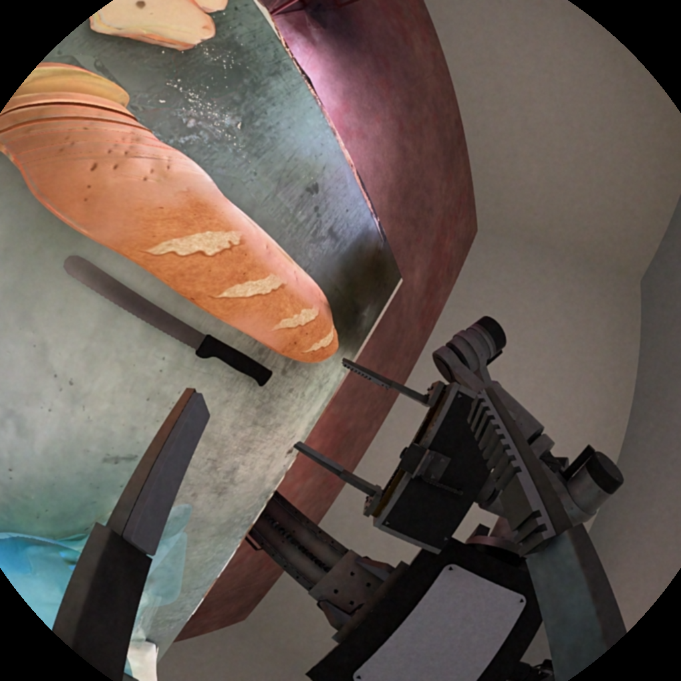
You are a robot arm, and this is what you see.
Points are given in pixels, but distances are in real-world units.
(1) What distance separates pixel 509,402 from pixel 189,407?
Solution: 34.6 cm
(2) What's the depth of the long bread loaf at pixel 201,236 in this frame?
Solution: 19.7 cm
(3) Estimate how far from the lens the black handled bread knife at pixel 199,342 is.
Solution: 28.6 cm
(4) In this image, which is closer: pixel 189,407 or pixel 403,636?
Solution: Pixel 189,407
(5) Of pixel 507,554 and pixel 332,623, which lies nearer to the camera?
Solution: Pixel 332,623
